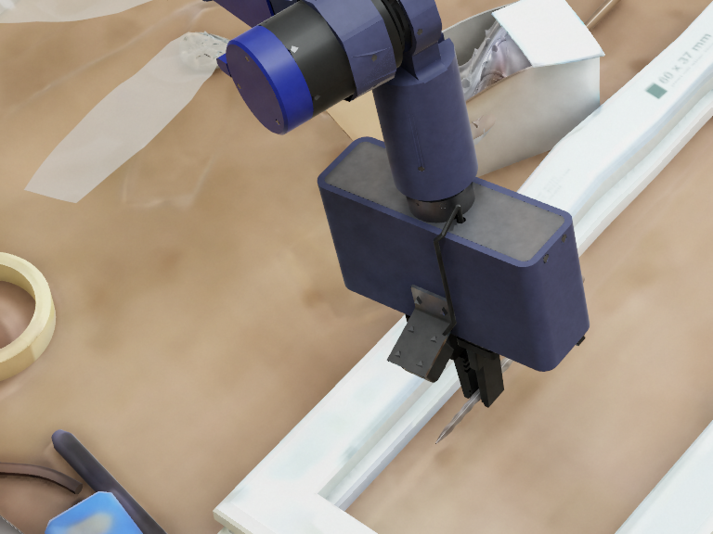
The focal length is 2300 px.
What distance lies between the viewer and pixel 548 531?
138.5cm

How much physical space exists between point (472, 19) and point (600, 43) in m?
0.123

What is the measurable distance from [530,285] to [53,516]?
1.219 feet

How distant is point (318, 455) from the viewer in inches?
54.39

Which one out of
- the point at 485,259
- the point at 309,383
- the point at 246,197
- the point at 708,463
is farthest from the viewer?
the point at 246,197

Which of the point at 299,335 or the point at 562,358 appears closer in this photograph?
the point at 562,358

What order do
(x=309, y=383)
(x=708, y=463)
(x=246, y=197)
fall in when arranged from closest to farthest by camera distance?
1. (x=708, y=463)
2. (x=309, y=383)
3. (x=246, y=197)

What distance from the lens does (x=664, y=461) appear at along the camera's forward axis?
4.634 feet

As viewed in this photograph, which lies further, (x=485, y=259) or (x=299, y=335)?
(x=299, y=335)

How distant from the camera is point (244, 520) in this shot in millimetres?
1358

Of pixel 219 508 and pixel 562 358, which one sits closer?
pixel 562 358

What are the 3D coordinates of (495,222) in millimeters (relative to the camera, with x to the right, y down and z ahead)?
(75, -24, 1235)

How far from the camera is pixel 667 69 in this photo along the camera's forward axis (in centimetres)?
156.8

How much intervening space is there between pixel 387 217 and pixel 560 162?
0.284 m

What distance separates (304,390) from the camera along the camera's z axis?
146.3 cm

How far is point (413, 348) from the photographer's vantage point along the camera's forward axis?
1.288m

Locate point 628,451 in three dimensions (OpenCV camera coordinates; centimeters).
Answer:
(16.8, 11.4, 141.8)

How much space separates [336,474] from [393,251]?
177 millimetres

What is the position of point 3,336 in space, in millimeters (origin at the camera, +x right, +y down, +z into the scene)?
(-232, 46, 1506)

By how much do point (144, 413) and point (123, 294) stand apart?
3.92 inches

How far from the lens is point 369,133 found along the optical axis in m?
1.503

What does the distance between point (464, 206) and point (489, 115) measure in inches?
11.85

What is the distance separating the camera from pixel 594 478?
1407mm
